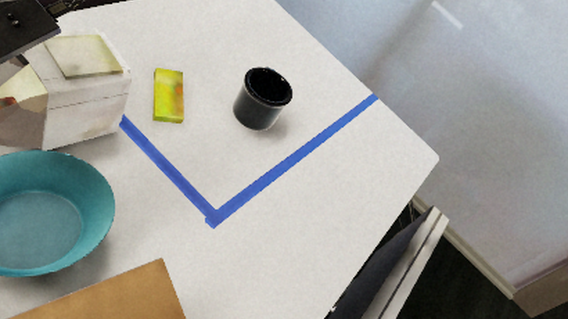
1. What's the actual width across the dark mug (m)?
It's about 0.095 m across.
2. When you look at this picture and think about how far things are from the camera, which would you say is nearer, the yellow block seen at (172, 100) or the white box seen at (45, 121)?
The white box is closer.
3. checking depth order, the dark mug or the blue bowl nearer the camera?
The blue bowl.
